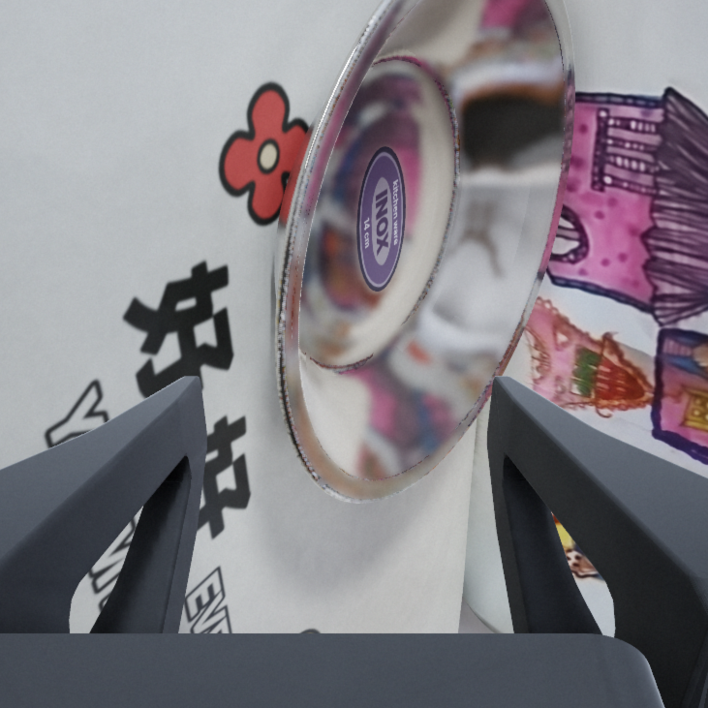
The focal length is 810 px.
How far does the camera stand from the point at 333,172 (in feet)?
0.673

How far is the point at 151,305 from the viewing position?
17.1 centimetres

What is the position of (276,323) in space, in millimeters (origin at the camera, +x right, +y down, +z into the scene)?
(-16, -6, 162)

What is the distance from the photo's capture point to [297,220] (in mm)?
156

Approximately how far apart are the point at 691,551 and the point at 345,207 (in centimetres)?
15.9

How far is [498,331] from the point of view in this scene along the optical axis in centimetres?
27.6

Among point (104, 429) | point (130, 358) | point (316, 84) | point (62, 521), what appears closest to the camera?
point (62, 521)

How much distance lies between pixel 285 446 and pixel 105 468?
0.143 m

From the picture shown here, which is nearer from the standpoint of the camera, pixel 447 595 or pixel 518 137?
pixel 518 137

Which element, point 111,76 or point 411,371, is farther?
point 411,371

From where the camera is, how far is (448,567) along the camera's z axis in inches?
15.15

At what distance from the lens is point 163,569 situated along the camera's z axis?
119 mm

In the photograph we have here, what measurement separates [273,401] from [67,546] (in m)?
0.140

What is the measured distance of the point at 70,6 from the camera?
0.134 meters

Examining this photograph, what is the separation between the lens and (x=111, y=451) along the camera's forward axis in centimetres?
9.4

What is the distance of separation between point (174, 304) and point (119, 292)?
0.053 ft

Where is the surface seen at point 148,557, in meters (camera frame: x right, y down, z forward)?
(-0.030, 0.030, 0.120)
